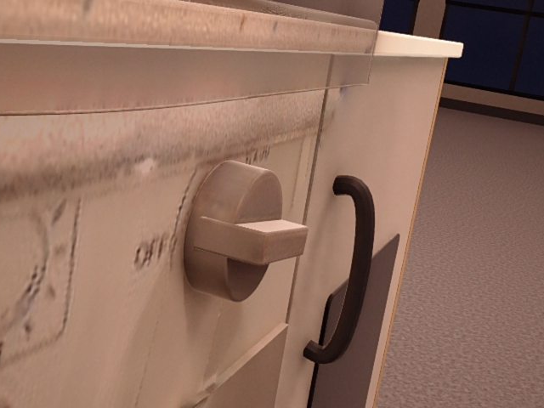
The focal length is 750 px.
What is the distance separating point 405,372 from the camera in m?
1.490

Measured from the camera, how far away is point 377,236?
0.458 m

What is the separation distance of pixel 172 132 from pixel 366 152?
20.8 centimetres

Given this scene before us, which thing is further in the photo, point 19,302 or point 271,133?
point 271,133

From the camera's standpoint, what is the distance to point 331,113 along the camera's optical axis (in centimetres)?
30.8

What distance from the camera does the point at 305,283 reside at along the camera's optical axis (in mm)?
332

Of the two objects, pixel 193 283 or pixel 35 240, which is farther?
pixel 193 283

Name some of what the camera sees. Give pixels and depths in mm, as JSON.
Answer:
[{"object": "oven knob", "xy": [218, 253], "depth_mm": 201}]

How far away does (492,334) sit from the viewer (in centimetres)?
176.3

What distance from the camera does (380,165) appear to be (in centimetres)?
41.8

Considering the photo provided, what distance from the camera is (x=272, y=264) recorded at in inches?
11.13

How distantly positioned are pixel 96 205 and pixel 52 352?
1.29 inches

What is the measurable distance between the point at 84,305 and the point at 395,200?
0.341 meters

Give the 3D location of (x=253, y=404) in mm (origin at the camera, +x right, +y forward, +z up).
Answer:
(-7, 290, -77)

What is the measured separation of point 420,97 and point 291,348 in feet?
0.704

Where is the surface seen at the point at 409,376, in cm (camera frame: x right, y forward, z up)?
(26.9, 147.8, -33.7)

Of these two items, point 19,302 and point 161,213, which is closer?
point 19,302

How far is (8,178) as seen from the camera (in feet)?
0.436
